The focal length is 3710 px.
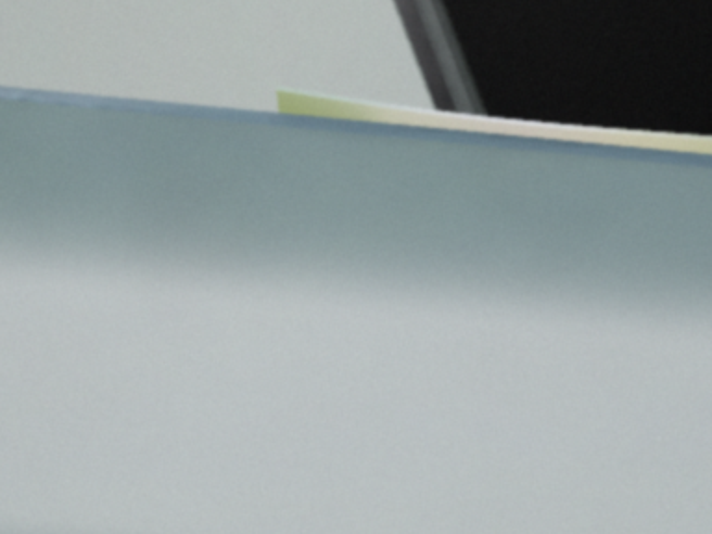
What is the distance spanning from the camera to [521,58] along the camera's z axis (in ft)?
4.239

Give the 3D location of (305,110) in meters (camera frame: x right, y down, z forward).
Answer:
(-0.004, -0.014, 0.326)

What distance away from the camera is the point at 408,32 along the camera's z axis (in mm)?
1459

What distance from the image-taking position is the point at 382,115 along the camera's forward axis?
32.3cm

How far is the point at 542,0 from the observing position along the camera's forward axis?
4.268ft

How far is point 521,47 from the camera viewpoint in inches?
50.94

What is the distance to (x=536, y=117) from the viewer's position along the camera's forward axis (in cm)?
128.2

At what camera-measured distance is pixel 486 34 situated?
51.06 inches

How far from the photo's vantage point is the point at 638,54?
4.231 feet

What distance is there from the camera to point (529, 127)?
32.0 centimetres
